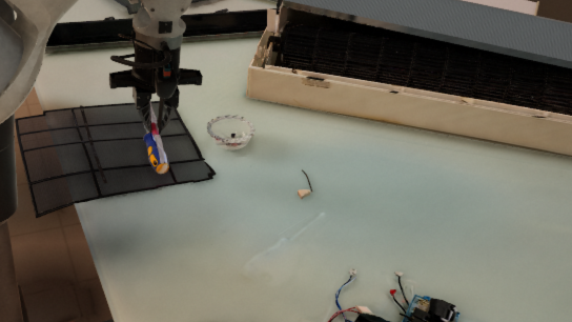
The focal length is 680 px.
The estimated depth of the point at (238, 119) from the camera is 130.4 cm.
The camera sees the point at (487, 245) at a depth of 113.8 cm.
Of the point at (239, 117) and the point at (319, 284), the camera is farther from the point at (239, 117).
